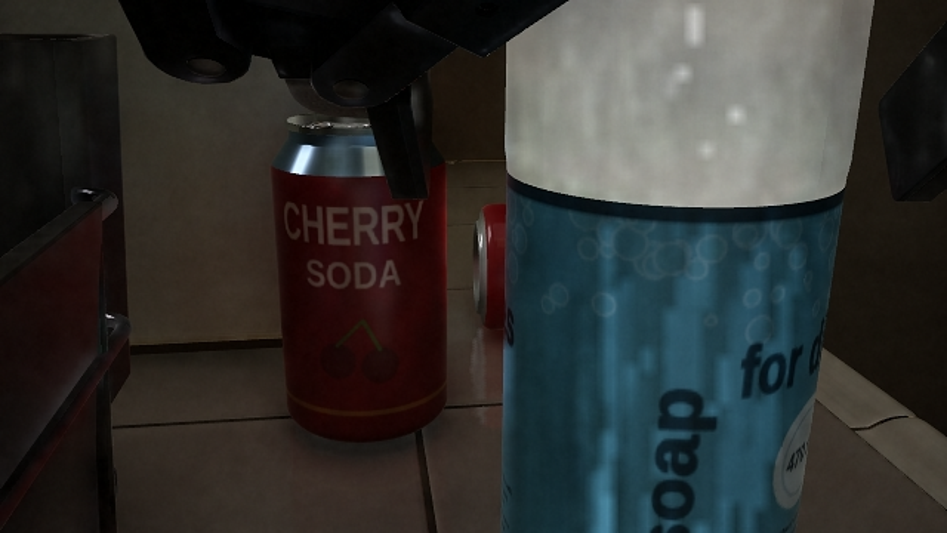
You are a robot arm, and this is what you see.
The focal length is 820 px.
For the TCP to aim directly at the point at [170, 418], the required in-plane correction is 16.2 centimeters to the left and 2.0 centimeters down.
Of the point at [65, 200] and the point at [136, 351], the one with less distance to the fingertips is the point at [65, 200].
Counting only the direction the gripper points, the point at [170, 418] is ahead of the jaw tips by 18.3 centimeters.
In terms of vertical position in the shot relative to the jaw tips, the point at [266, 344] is further down.
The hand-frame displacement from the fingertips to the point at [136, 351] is 19.6 centimeters to the left, 1.7 centimeters up and 21.8 centimeters forward.
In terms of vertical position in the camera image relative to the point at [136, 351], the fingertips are further up.
